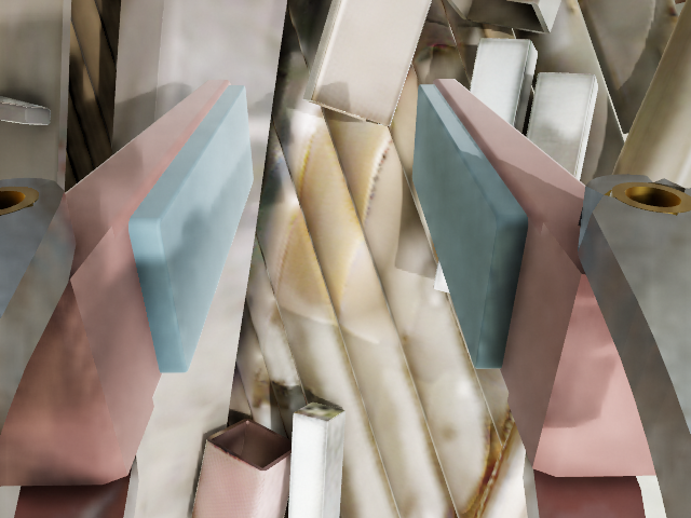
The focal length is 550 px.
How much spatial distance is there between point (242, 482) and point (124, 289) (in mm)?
152

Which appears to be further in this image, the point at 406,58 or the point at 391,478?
the point at 391,478

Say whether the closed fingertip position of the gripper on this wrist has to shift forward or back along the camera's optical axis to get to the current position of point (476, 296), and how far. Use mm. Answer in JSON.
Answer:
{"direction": "back", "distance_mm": 46}

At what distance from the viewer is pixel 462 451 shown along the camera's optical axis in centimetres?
17.4

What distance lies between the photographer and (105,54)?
240 mm

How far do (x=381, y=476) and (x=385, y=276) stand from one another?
70 mm

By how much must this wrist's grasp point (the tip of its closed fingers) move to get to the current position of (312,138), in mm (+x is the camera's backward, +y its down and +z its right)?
(-85, -18, -9)

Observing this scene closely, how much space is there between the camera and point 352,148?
0.186 metres

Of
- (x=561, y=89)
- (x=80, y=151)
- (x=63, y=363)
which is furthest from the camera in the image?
(x=80, y=151)

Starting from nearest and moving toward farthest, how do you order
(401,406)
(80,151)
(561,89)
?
(561,89), (401,406), (80,151)

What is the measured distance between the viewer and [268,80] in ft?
0.560

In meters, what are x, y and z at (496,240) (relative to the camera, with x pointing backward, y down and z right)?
(-0.054, -0.002, 0.015)

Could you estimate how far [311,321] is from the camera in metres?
0.198

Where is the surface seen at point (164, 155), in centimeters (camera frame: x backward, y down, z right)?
(-6.6, -1.2, -2.2)

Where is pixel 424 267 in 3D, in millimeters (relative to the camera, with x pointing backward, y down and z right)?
(-178, 3, 26)

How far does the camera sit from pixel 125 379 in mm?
52

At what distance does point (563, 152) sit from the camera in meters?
0.140

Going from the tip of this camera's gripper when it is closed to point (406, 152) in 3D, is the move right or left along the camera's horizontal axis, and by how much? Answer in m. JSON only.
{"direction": "right", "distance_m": 0.022}

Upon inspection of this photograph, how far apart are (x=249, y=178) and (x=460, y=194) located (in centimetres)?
5.2

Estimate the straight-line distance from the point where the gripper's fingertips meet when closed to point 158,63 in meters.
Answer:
0.063

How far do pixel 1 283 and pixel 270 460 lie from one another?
0.190 metres

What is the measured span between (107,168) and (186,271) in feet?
0.048

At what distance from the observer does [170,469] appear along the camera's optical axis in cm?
18.6

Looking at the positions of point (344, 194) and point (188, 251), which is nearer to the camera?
point (188, 251)

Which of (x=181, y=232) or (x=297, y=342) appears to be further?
(x=297, y=342)

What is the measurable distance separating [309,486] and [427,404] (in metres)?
0.049

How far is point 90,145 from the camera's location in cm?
24.6
